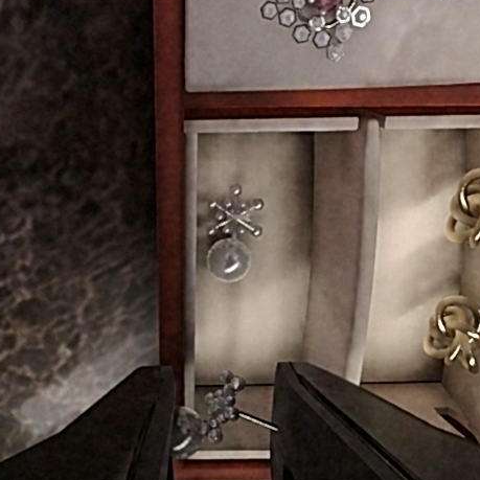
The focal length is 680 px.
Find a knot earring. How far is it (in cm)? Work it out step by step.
Pixel: (443, 323)
Opposite edges: (446, 363), (473, 300)
Size in pixels = sqrt((473 - 446)^2 + (363 - 300)^2) = 69 px
Actual size ≈ 1.1 cm
Depth = focal length * actual size / size in pixels = 680 * 1.1 / 69 = 10.8 cm
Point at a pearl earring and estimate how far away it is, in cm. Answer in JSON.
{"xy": [195, 432], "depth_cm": 9.0}
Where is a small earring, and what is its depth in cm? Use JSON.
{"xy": [461, 210], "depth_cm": 10.0}
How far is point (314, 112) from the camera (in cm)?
8.9
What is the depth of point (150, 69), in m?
0.106
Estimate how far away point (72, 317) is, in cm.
12.5
